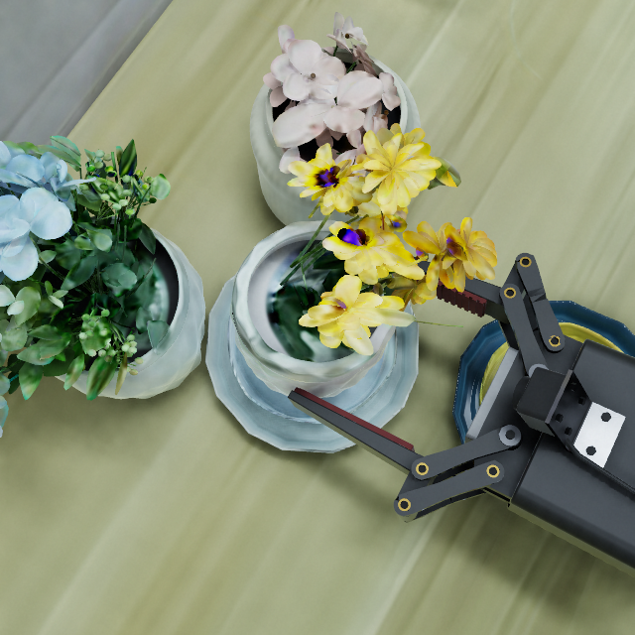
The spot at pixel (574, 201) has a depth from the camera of twenty-one inches.
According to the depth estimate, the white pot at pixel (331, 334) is thirteen inches from the camera.
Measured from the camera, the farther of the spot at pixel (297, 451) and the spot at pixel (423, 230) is the spot at pixel (297, 451).
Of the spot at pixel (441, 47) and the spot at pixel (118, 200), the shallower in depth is the spot at pixel (118, 200).
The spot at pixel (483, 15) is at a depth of twenty-three inches.
